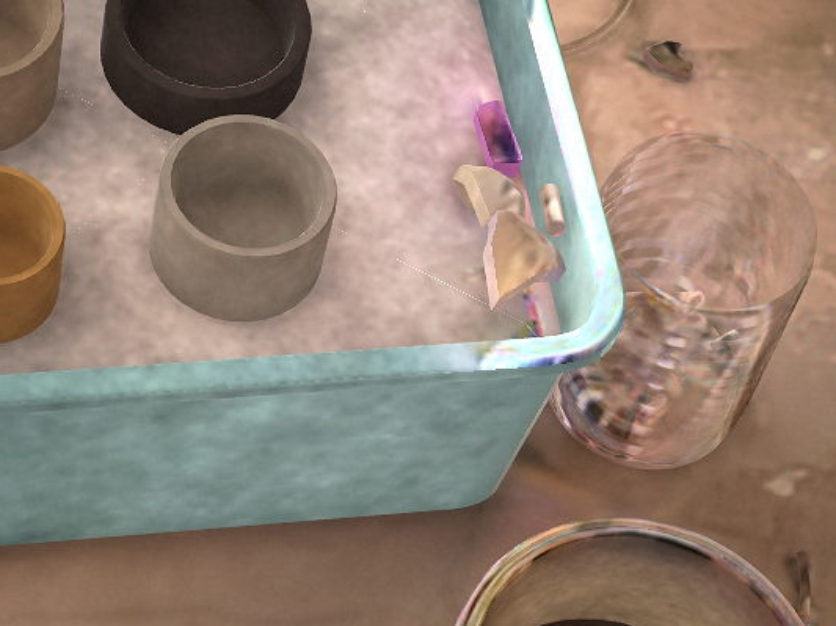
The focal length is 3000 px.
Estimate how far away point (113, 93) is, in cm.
127.0
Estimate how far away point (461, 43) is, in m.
1.313
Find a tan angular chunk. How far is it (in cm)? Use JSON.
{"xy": [521, 245], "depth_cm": 121.1}
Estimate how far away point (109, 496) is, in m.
1.254
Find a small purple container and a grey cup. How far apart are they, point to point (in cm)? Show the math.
Small purple container: pixel (505, 146), depth ≈ 127.4 cm
Grey cup: pixel (220, 251), depth ≈ 117.5 cm
Offset in the image plane ≈ 12.6 cm
Depth offset = 127.4 − 117.5 = 9.9 cm
Distance = √(offset in the image plane² + depth offset²) = √(12.6² + 9.9²) = 16.0 cm
